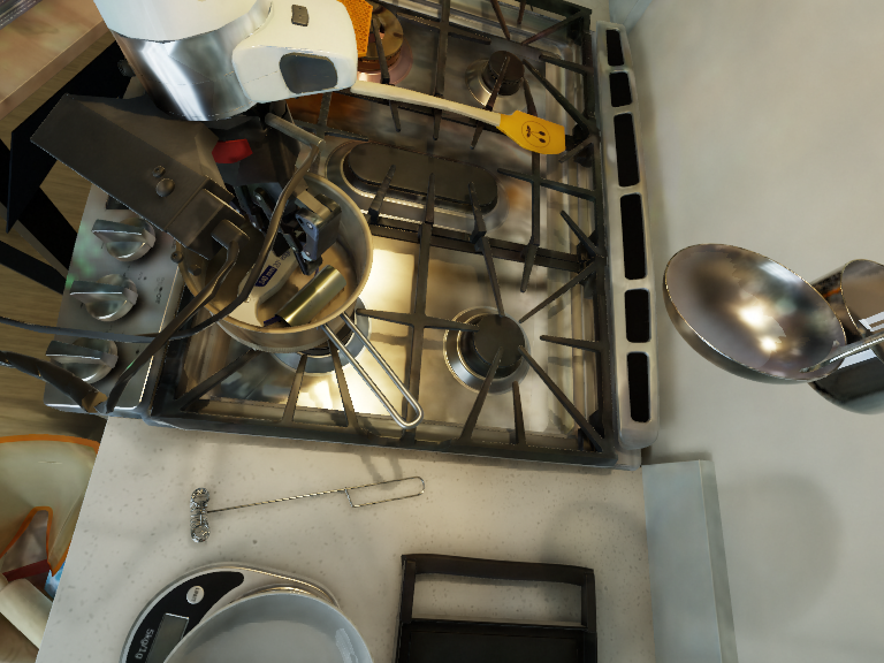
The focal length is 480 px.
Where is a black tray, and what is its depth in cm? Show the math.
Position in the image: (467, 634)
Edge pixels: (398, 607), (595, 607)
Size in pixels = 595 − 398 = 197 px
Physical size ≈ 21.9 cm
Distance = focal length × physical size ÷ size in pixels = 480 × 21.9 ÷ 197 = 53.4 cm
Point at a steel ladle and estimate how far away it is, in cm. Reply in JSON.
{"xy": [754, 294], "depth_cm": 24.8}
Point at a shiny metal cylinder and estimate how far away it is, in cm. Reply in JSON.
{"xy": [292, 309], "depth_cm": 50.0}
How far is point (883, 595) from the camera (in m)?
0.372
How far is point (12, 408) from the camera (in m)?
1.230
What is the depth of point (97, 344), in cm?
48.5
